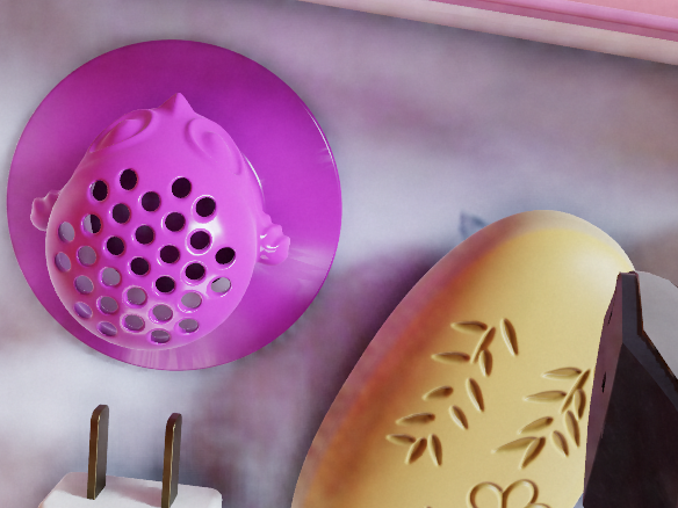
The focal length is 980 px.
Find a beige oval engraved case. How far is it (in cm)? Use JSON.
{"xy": [505, 438], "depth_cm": 15.0}
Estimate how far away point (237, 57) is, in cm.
16.5
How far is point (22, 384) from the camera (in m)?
0.176
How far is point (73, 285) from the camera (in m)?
0.130
